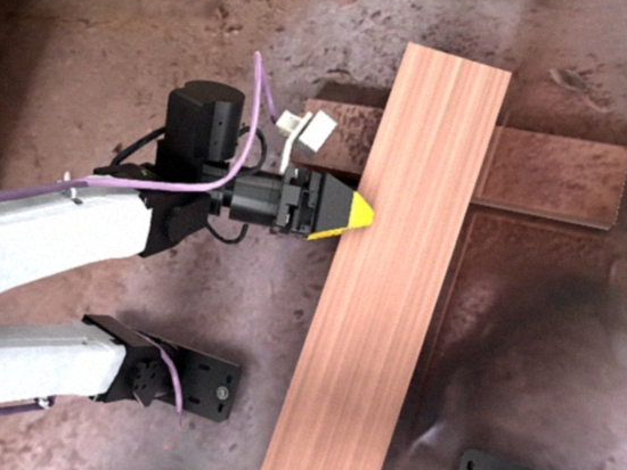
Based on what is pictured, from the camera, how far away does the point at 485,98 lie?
578 mm

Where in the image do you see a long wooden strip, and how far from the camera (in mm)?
(326,403), 544 mm

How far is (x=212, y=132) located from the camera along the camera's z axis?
1.654 feet

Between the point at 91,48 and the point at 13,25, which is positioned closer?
the point at 91,48

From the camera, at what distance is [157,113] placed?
0.76 m

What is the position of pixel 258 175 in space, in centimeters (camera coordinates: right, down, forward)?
(-5.5, -5.8, 54.8)

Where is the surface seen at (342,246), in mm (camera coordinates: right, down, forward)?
(30, 13, 565)

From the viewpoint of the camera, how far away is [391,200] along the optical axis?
1.865 feet

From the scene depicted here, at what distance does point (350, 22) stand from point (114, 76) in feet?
1.14

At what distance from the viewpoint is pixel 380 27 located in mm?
697

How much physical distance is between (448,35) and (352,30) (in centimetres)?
12.0

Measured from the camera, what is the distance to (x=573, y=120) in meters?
0.61

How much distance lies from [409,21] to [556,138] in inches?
9.34

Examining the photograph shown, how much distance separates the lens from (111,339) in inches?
20.33

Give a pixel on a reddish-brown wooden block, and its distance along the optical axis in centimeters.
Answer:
(570, 189), 56.9 centimeters

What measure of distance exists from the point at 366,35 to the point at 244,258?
321mm

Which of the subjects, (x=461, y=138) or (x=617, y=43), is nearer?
(x=461, y=138)

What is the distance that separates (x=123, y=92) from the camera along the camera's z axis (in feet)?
2.58

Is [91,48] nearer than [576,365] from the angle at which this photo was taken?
No
